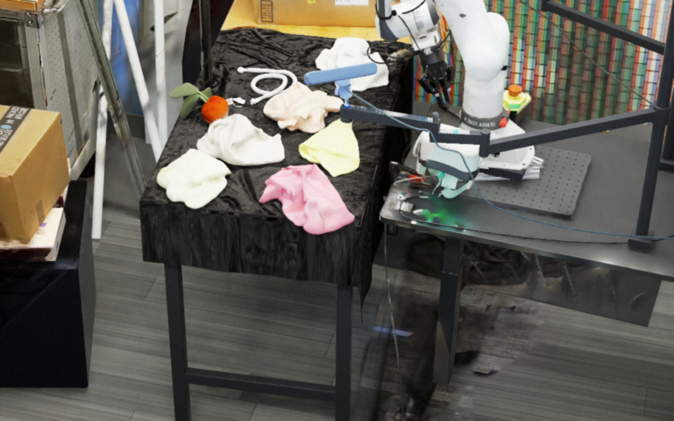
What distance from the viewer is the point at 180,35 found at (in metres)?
5.63

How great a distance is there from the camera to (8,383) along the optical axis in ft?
15.88

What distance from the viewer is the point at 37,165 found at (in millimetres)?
4548

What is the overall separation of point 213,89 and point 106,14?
3.505ft

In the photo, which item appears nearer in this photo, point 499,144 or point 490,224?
point 499,144

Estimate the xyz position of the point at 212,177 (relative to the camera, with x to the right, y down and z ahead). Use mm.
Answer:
(-334, -89, 4206)

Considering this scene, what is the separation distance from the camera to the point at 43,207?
181.78 inches

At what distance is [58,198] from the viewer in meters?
4.72

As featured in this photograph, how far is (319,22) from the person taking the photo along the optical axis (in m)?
4.92

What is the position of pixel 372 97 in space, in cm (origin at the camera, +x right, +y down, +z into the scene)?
(10.5, -33.2, 460.0)

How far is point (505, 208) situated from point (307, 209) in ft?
1.93

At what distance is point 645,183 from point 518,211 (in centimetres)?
38.7

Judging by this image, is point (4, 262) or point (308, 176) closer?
point (308, 176)

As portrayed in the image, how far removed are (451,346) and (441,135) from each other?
118.6 centimetres

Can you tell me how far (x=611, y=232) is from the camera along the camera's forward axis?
166.66 inches

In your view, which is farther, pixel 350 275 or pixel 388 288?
pixel 388 288

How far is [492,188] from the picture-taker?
4357 mm
